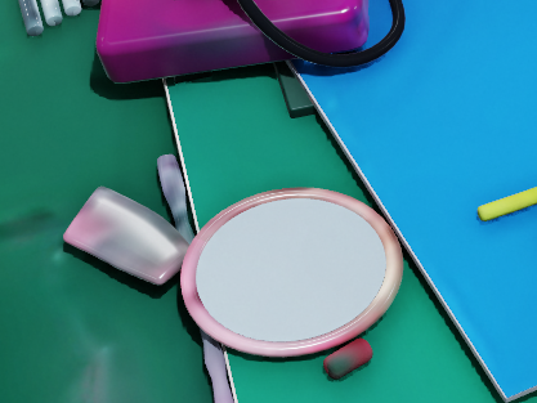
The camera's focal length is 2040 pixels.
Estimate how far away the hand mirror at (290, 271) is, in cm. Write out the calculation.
Physical size ≈ 11.0 cm
Opposite edges: (122, 271), (403, 271)
Apparent size = 403 - 122 = 281 px
Depth = focal length * physical size / apparent size = 2040 * 11.0 / 281 = 79.9 cm
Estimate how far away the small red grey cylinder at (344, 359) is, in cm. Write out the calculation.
Physical size ≈ 2.0 cm
Opposite edges: (325, 371), (370, 345)
Apparent size = sqrt((370 - 325)^2 + (371 - 345)^2) = 52 px
Depth = focal length * physical size / apparent size = 2040 * 2.0 / 52 = 78.5 cm
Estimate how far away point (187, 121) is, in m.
0.85
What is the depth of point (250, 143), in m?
0.84
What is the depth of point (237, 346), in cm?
77.5
